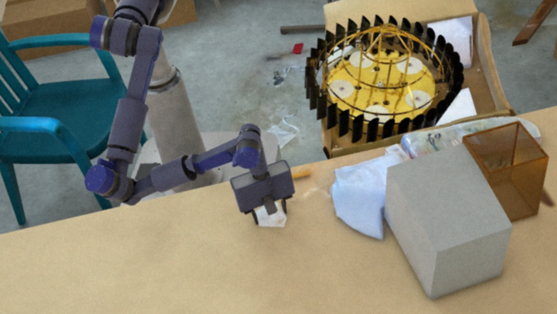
Q1. Please tell me the depth of pixel (451, 92) as seen from the camera. In cm, please. Answer in a sentence.
A1. The picture puts pixel (451, 92) at a depth of 201 centimeters.

Q2. How far does pixel (362, 179) lie from the point of view of this shot? In cm, please. Answer in a sentence.
A2. From the look of it, pixel (362, 179) is 173 centimeters from the camera.

Q3. Please estimate how far the teal chair at (77, 135) lies from pixel (297, 90). In cm, please. Answer in a sentence.
A3. The vector from the teal chair at (77, 135) to pixel (297, 90) has a length of 120 centimeters.

Q4. I want the one farther from the camera, the transparent amber container at (525, 176) or the teal chair at (77, 135). Answer in a sentence.
A4. Of the transparent amber container at (525, 176) and the teal chair at (77, 135), the more distant from the viewpoint is the teal chair.

Q5. how far is pixel (27, 113) from the white pouch at (368, 191) in real life
In cm, please. Answer in a sentence.
A5. The distance separating the white pouch at (368, 191) and pixel (27, 113) is roughly 178 centimeters.

Q6. Let me know whether the grey carton at (443, 250) is farther from the camera than 70 centimeters. Return a boolean.
A6. True

Q7. So how far is the grey carton at (443, 250) from the transparent amber container at (525, 176)? In cm, please. Answer in a sentence.
A7. The transparent amber container at (525, 176) lies at a distance from the grey carton at (443, 250) of about 30 centimeters.

